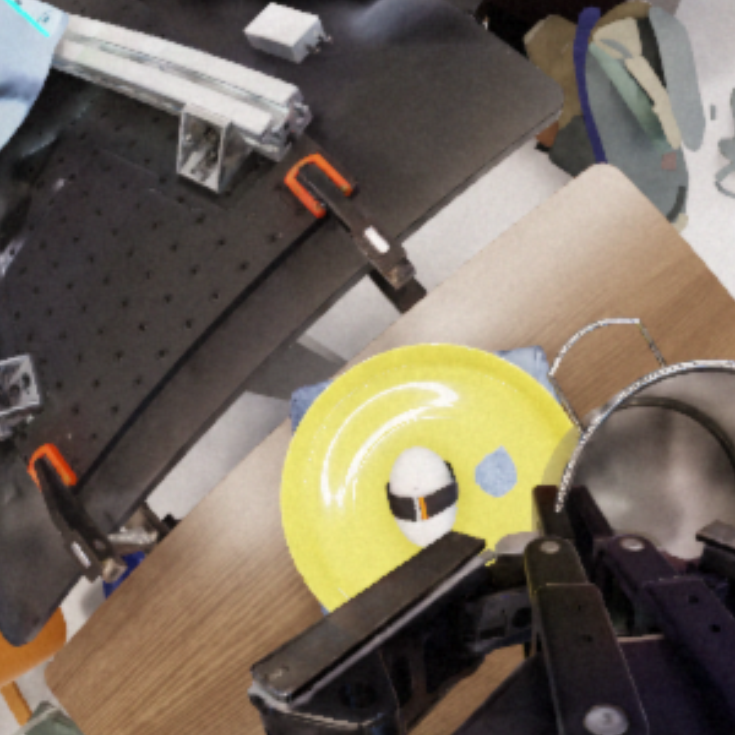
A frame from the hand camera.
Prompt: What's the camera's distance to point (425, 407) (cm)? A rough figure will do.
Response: Maybe 34cm.

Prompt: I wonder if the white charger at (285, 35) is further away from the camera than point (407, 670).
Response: yep

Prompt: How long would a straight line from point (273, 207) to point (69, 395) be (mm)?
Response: Just about 190mm.

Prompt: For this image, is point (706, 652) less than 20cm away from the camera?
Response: yep

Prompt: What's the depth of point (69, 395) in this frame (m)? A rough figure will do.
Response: About 0.37m from the camera.

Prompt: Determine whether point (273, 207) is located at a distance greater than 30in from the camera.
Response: nope

